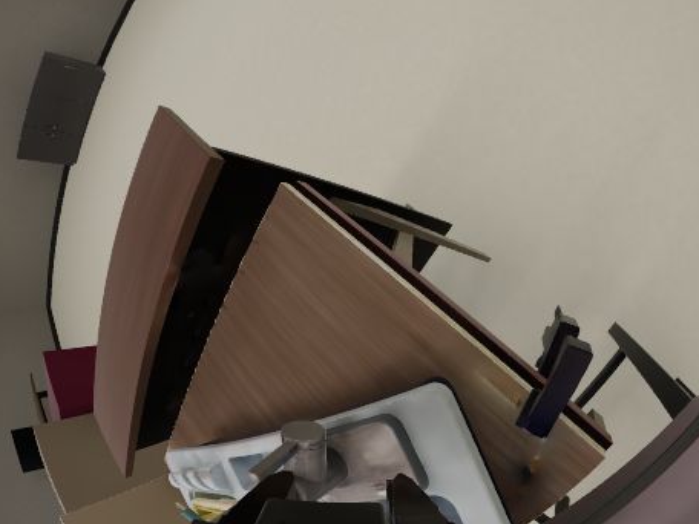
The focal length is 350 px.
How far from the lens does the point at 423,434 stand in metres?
0.176

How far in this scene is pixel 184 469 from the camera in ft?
1.070

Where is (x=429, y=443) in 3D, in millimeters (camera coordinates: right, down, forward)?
(45, 103, 174)

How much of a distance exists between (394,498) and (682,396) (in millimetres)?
447

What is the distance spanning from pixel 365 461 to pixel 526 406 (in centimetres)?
12.1

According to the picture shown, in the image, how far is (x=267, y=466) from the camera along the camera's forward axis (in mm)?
144

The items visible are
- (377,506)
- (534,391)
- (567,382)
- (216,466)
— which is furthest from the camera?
(216,466)

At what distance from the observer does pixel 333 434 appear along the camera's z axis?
200 millimetres

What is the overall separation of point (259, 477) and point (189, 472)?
23.4cm

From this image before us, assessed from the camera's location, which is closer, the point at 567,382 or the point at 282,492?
the point at 282,492

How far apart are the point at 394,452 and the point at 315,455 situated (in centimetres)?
4.5

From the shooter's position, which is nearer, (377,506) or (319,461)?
(377,506)

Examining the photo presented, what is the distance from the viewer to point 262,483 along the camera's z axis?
0.380 feet

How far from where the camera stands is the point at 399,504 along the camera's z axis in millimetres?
100

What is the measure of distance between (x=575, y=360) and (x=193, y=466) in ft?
1.246

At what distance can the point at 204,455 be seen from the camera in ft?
0.975

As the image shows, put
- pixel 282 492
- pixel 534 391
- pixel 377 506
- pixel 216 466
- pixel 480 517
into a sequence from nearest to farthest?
pixel 377 506 → pixel 282 492 → pixel 480 517 → pixel 534 391 → pixel 216 466

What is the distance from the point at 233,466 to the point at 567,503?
105.9 cm

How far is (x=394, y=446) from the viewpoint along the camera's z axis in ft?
0.582

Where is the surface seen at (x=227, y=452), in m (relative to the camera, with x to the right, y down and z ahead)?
(-0.114, 0.177, 0.274)

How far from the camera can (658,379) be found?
0.356m

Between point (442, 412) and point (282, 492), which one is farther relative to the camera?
point (442, 412)

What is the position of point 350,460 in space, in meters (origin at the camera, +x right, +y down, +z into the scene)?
(0.000, 0.125, 0.193)
